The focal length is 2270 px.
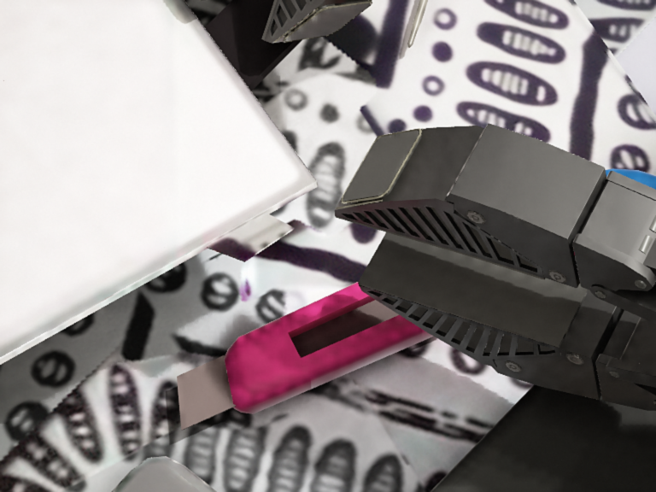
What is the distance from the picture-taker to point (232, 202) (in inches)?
26.53

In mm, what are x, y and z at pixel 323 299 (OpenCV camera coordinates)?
(-1, 17, 720)

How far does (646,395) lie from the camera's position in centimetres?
64.4

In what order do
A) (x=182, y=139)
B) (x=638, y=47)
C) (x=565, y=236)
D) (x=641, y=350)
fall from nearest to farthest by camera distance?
(x=565, y=236), (x=641, y=350), (x=182, y=139), (x=638, y=47)

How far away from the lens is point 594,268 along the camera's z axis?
0.597m

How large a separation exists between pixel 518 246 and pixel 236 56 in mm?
141

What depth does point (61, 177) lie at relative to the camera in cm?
69.1

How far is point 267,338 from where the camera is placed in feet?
2.340

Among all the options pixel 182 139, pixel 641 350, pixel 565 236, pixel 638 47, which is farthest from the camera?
pixel 638 47

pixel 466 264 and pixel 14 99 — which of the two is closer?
pixel 466 264

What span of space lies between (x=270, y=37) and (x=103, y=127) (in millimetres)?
59

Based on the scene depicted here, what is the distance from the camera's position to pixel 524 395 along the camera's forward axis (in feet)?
2.292

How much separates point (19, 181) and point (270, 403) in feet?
0.343

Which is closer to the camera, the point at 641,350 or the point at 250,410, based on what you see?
the point at 641,350

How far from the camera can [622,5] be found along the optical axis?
0.850m

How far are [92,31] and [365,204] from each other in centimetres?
13.8

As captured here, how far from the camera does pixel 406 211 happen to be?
0.621 meters

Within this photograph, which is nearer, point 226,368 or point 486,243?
point 486,243

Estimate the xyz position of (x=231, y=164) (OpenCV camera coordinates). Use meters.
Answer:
(-0.029, -0.024, 0.681)

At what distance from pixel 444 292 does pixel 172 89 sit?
0.361 feet

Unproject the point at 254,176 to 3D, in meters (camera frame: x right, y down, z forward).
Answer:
(-0.022, -0.021, 0.677)

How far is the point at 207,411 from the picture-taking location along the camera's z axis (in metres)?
0.709

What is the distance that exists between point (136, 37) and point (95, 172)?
2.03 inches
